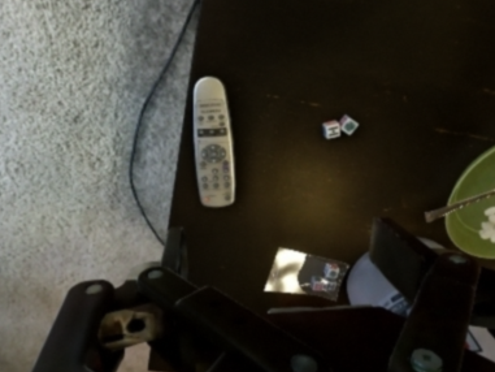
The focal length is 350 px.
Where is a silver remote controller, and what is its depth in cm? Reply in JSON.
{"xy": [218, 154], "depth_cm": 42.4}
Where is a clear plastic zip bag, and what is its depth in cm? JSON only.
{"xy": [321, 280], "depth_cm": 52.3}
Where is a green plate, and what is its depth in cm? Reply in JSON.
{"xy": [481, 173], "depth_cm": 45.6}
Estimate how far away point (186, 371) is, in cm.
10.0
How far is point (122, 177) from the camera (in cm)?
89.5
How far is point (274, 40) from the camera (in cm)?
38.3
